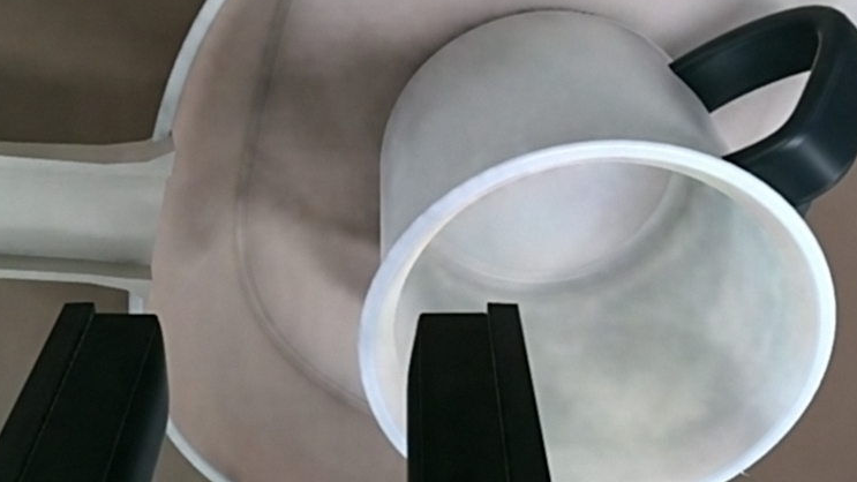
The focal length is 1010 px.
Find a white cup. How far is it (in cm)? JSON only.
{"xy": [646, 271], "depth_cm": 27.9}
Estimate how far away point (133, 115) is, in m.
0.27
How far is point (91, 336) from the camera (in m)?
0.15
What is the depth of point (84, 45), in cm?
26.5
